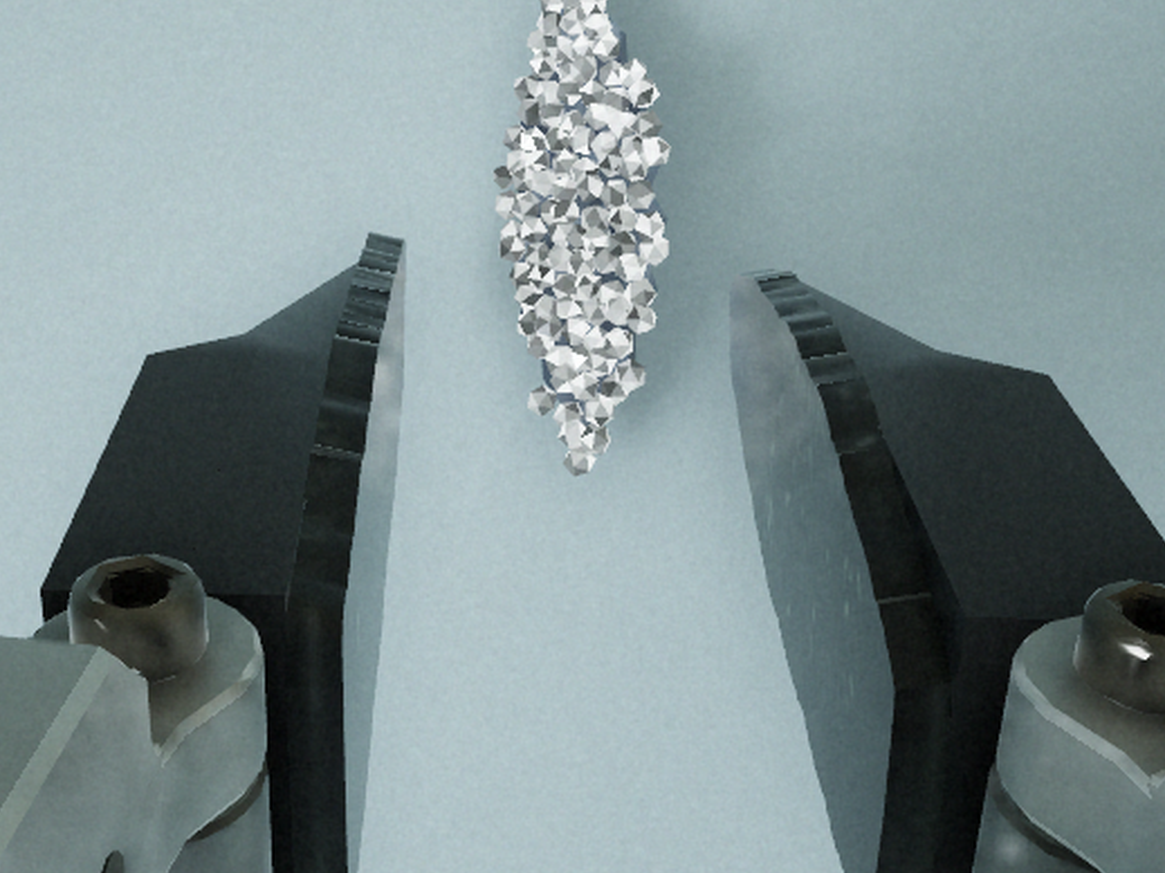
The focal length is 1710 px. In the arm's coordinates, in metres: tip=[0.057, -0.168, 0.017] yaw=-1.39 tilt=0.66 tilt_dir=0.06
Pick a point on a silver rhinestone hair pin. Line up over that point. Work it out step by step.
Silver rhinestone hair pin: pixel (604, 167)
Going straight down, the gripper lands at: (553, 322)
Error right in the picture ≈ 0.003 m
Error up in the picture ≈ 0.013 m
Picture right, in the arm's axes = (cos(yaw), sin(yaw)) = (cos(-1.39), sin(-1.39)) = (0.180, -0.984)
Picture up, in the arm's axes = (-sin(yaw), cos(yaw)) = (0.984, 0.180)
Move = error right × picture right + error up × picture up = 0.003 × (0.180, -0.984) + 0.013 × (0.984, 0.180) = (0.013, -0.001) m
New position = tip + move = (0.057, -0.168) + (0.013, -0.001) = (0.070, -0.169) m
Length of the move = √(0.013² + (-0.001)²) = 0.013 m
Lined up before the move (within 0.02 m)? 0.013 < 0.02, so yes
